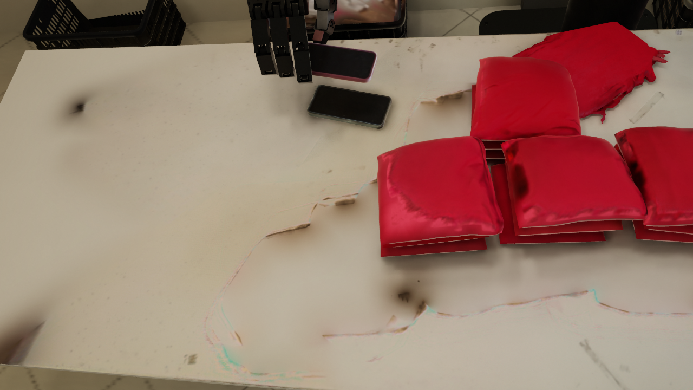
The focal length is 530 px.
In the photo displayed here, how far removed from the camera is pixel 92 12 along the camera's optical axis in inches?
100.26

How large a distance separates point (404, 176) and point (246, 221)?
36.7 centimetres

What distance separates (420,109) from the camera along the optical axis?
3.737 feet

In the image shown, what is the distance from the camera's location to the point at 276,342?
0.95m

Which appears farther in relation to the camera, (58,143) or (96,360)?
(58,143)

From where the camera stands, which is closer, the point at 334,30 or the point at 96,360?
the point at 96,360

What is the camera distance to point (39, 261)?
3.612ft

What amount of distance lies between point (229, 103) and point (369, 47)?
350mm

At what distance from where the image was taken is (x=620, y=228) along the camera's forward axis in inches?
34.66

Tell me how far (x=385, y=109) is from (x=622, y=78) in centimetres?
47.9

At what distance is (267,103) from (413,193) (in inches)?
19.66

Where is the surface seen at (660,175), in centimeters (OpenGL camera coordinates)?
(49.1, 3.0, -83.5)

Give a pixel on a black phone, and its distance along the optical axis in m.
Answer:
[362, 70], 1.016 m

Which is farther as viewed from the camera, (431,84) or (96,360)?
(431,84)

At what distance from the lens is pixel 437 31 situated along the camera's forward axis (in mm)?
2296

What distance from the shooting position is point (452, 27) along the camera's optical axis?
229.3 centimetres

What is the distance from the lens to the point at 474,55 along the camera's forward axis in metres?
1.19

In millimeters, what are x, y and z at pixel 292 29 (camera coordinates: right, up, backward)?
(-95, 292, -942)
